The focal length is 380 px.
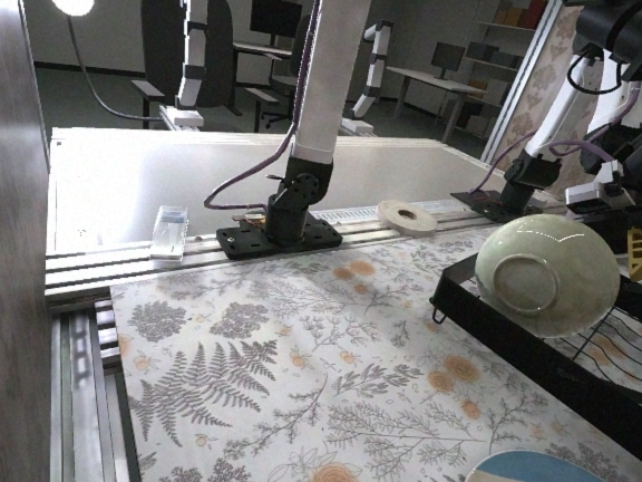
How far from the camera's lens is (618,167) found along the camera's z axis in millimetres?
482

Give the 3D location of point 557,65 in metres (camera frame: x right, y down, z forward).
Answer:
(0.675, -0.502, 1.097)

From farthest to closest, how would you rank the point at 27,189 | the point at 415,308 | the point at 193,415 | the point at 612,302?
1. the point at 415,308
2. the point at 612,302
3. the point at 27,189
4. the point at 193,415

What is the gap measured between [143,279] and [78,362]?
0.112 metres

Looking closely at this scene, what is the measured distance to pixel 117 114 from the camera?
101.3 centimetres

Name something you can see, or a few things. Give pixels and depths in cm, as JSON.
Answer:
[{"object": "light green bowl", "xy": [565, 283], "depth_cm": 42.2}, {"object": "black dish rack", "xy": [475, 318], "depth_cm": 45.8}, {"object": "clear plastic case", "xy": [175, 230], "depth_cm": 53.1}]

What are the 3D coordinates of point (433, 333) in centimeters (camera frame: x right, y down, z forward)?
(14.4, 11.9, 49.1)

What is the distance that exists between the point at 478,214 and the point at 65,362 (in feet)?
2.719

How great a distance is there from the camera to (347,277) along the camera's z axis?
1.831 feet

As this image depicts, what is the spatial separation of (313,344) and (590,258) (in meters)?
0.317

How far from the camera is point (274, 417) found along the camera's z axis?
0.343 metres

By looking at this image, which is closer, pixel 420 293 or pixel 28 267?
pixel 28 267

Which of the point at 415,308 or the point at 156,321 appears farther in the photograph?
the point at 415,308

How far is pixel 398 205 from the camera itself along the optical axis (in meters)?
0.789

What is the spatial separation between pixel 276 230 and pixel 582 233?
1.256ft

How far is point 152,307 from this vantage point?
1.399ft

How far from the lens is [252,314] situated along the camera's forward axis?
451 millimetres

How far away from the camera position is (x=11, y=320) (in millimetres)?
244
